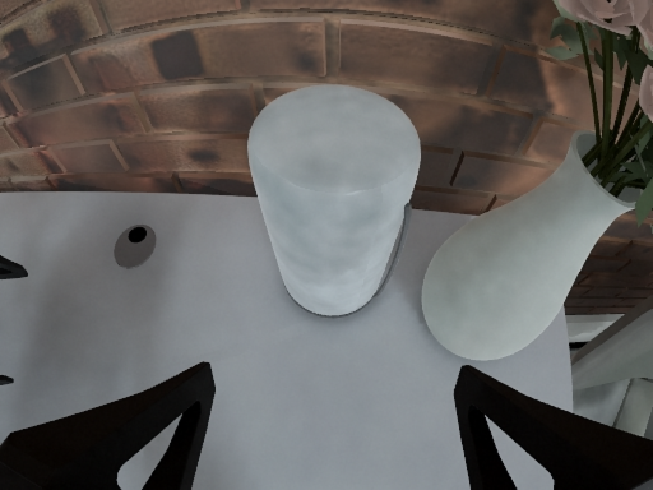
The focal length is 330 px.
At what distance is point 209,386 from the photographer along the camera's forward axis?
0.106 m

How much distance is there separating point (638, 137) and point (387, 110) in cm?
12.2

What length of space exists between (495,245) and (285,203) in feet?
0.422

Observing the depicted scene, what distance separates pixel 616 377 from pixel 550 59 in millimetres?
581

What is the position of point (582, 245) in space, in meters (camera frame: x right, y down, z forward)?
(0.136, 0.000, 0.140)

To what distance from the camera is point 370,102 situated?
166mm

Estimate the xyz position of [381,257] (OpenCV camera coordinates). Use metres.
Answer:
(0.035, 0.008, 0.208)

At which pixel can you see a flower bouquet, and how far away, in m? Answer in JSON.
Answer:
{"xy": [640, 135], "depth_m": 0.077}

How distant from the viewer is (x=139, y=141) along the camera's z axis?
311mm

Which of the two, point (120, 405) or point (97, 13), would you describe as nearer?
point (120, 405)

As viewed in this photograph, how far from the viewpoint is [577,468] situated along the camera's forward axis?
4.1 cm

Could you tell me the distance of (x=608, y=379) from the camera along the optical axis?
42.1 centimetres

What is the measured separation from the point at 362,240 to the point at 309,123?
0.065 meters

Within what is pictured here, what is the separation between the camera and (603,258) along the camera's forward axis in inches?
17.15

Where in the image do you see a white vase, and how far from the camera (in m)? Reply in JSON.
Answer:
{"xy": [555, 229], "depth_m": 0.144}

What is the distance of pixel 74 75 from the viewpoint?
0.761ft

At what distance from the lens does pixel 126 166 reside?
1.162 ft

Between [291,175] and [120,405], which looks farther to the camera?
[291,175]

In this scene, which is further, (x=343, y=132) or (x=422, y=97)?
(x=422, y=97)
